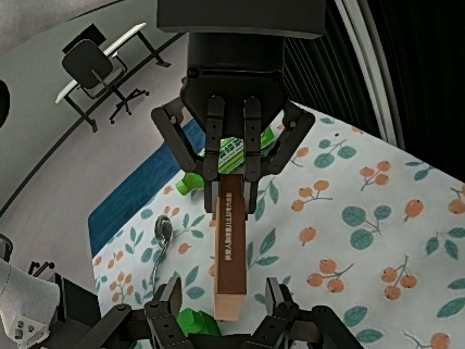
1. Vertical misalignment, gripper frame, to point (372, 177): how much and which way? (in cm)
up 5.7
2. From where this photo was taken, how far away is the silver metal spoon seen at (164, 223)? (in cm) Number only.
55.8
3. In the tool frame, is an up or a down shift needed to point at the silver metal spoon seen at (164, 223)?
down
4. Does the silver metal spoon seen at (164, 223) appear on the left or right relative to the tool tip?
left
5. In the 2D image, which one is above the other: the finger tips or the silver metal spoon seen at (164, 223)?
the silver metal spoon seen at (164, 223)
